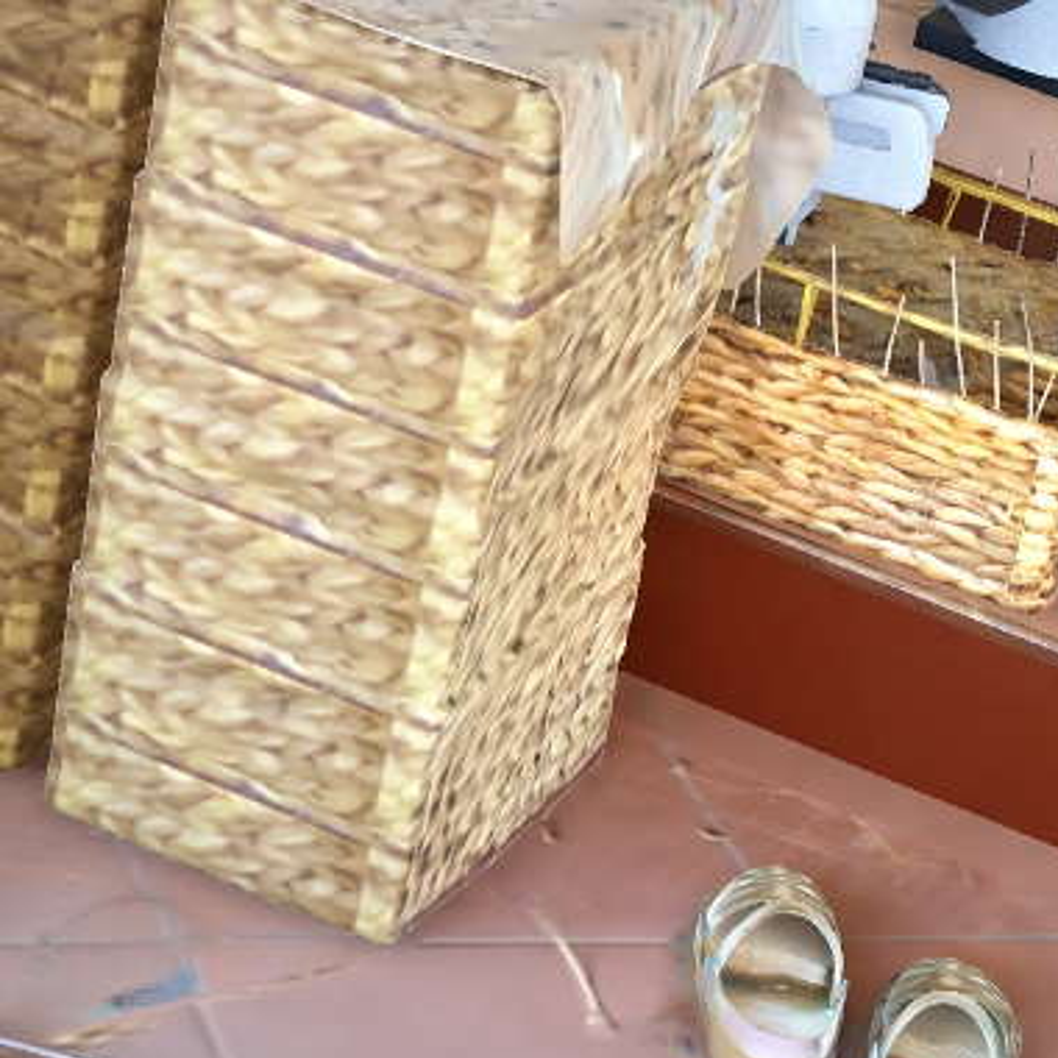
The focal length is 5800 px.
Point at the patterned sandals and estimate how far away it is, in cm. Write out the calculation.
Location: (758, 928)
Edges: (696, 967), (842, 967)
Apparent span = 842 - 696 = 146 px
Physical span: about 8.9 cm
Distance = focal length * physical span / apparent span = 5800 * 8.9 / 146 = 353.6 cm
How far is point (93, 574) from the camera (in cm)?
349.5
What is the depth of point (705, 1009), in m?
3.492
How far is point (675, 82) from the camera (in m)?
3.375
